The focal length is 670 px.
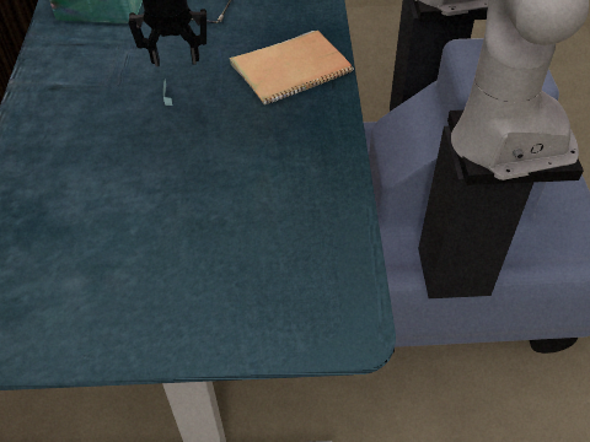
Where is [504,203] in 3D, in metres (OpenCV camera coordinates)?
(0.390, -0.033, 1.244)

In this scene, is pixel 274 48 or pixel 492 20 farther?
pixel 274 48

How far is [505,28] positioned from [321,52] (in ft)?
1.55

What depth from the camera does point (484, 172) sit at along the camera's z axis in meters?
1.16

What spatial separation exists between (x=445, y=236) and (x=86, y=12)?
36.09 inches

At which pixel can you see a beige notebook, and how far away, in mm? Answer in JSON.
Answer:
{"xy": [312, 64], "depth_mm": 1389}

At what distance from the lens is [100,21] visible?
1504 mm

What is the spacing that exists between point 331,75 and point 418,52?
32.4 centimetres

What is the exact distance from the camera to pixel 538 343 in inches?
68.74

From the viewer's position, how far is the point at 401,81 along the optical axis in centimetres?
169.4

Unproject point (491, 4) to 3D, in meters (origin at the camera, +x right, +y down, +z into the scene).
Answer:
(0.303, -0.336, 1.035)

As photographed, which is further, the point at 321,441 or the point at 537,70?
the point at 321,441

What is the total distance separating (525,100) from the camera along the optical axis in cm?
107.7

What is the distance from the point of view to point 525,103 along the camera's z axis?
1.08 metres

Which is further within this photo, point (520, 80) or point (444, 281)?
point (444, 281)

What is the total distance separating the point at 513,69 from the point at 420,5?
0.53 metres

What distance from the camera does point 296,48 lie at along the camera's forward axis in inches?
56.06

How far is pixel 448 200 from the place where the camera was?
1271 mm
